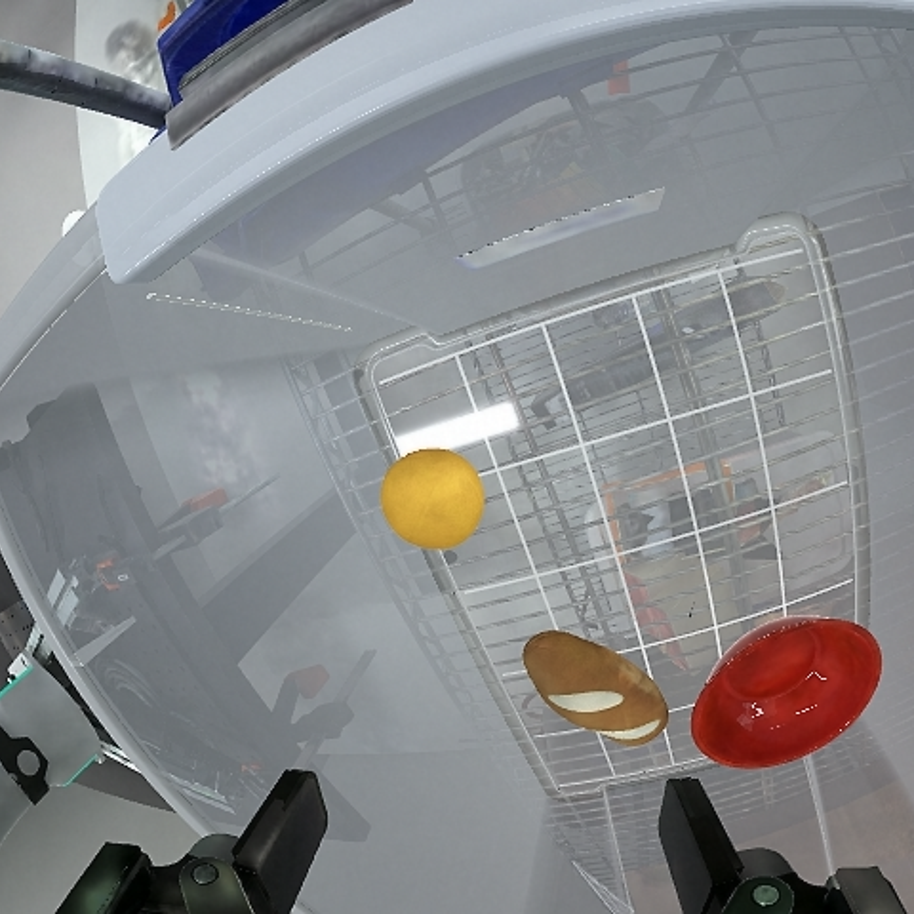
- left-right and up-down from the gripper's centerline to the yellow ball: left 0.043 metres and up 0.062 metres
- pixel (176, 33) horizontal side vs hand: left
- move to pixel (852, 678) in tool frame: right 0.282 metres, down 0.110 metres and forward 0.194 metres
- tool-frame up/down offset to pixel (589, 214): up 0.158 metres
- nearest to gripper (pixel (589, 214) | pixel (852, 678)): pixel (589, 214)
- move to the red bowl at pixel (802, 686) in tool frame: right 0.255 metres, down 0.130 metres and forward 0.230 metres
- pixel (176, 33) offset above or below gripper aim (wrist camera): up 0.303 metres
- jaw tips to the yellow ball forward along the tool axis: 0.170 metres
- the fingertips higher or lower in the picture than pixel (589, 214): lower
